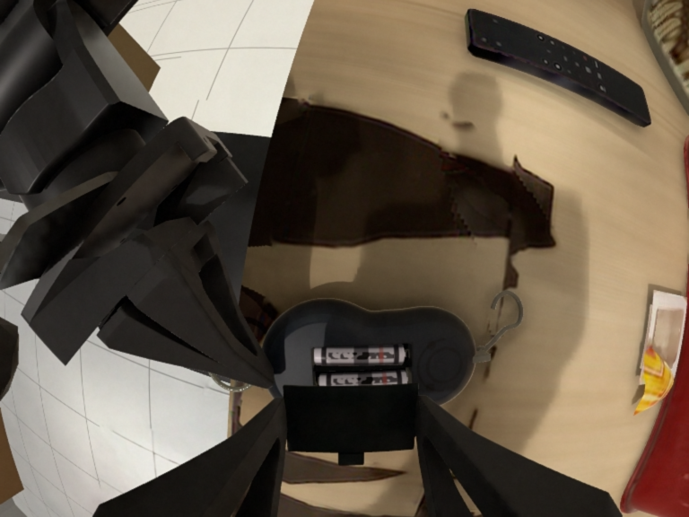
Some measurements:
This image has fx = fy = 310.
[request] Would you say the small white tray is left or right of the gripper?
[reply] Right
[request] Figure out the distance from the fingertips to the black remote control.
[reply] 26 cm
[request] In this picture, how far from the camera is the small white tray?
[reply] 14 cm
